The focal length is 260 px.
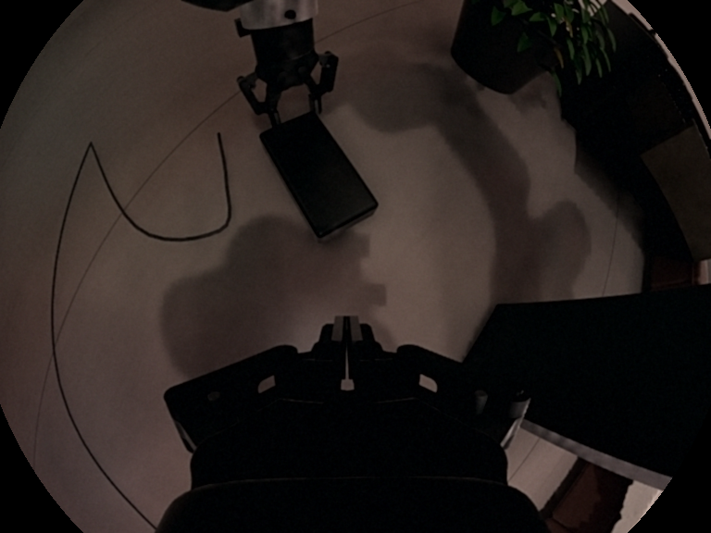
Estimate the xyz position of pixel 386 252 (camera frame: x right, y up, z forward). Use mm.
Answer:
(42, 20, 356)

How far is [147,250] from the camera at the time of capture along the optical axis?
30.9 centimetres

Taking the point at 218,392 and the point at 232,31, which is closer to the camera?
the point at 218,392

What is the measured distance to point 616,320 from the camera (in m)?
0.148

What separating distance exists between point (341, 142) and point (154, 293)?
0.362m

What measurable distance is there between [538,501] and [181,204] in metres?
0.935

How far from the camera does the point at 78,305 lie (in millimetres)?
272

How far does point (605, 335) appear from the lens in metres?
0.152

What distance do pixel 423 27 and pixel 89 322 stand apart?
3.186ft

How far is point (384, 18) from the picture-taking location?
1.483 ft

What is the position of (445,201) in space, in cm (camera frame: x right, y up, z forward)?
(14.0, 10.1, 38.2)

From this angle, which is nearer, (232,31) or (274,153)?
(274,153)

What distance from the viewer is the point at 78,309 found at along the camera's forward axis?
0.271 meters

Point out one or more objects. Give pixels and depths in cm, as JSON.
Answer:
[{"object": "power brick", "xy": [310, 165], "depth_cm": 31.8}]

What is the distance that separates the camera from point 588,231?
0.432m

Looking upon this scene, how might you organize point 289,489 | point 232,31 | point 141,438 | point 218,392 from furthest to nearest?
point 232,31, point 141,438, point 218,392, point 289,489

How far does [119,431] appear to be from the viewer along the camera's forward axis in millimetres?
252

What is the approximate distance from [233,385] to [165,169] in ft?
1.372
